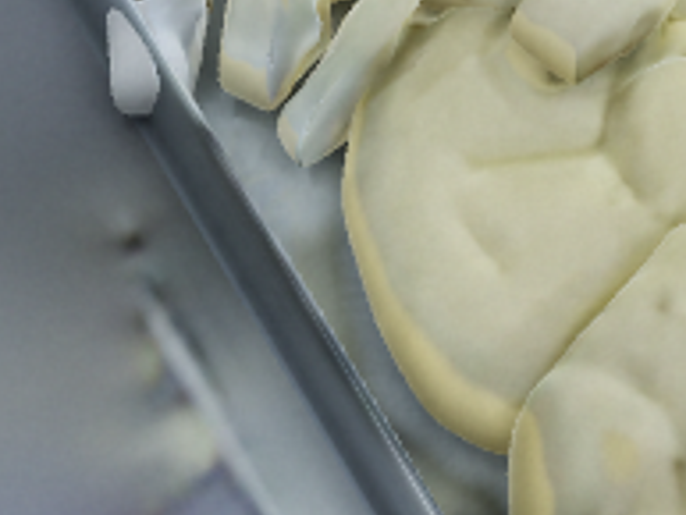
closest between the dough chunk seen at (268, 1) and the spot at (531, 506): spot at (531, 506)
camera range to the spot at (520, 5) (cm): 76.1
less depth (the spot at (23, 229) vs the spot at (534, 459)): spot at (534, 459)
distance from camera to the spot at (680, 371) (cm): 64.9
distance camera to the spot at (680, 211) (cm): 72.2
